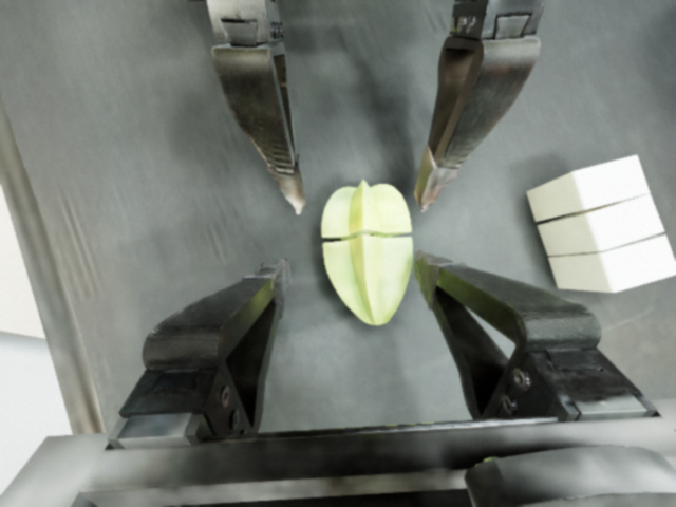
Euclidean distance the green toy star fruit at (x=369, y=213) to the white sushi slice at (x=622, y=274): 0.13 m
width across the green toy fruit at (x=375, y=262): 0.04 m
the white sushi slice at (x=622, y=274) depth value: 0.14 m
